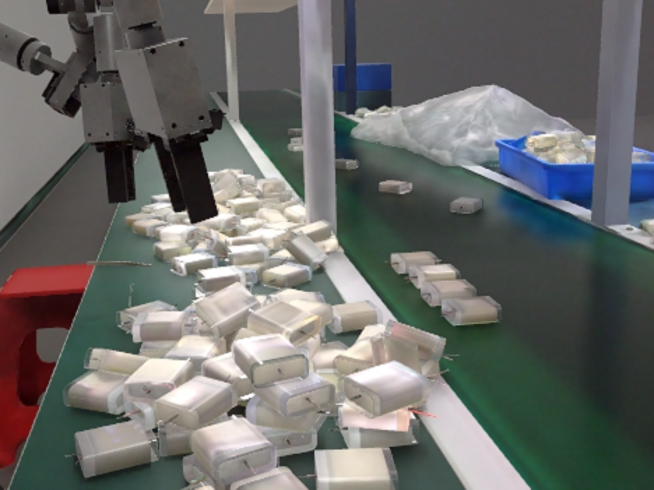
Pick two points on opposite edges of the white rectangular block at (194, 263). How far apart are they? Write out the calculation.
Real size: about 6.6 cm
Endpoints: (169, 268), (216, 259)
Size in pixels = sqrt((216 - 169)^2 + (268 - 259)^2) = 48 px
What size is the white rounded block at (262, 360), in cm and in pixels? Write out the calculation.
Real size: about 4.8 cm
Endpoints: (237, 366), (301, 353)
Size in pixels = sqrt((301 - 237)^2 + (366 - 353)^2) = 65 px
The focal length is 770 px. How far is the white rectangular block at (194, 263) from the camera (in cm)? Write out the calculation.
Distance from the camera = focal length * real size / size in pixels = 770 * 6.6 / 48 = 105.9 cm
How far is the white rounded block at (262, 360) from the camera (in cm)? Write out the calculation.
Distance from the camera = focal length * real size / size in pixels = 770 * 4.8 / 65 = 56.9 cm
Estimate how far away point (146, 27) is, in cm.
73.0
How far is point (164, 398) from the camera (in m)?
0.56
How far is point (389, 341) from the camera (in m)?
0.60
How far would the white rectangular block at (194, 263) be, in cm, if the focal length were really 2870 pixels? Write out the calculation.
Distance from the camera = focal length * real size / size in pixels = 2870 * 6.6 / 48 = 394.6 cm
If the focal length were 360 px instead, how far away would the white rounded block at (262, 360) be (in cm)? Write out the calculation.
Distance from the camera = focal length * real size / size in pixels = 360 * 4.8 / 65 = 26.6 cm
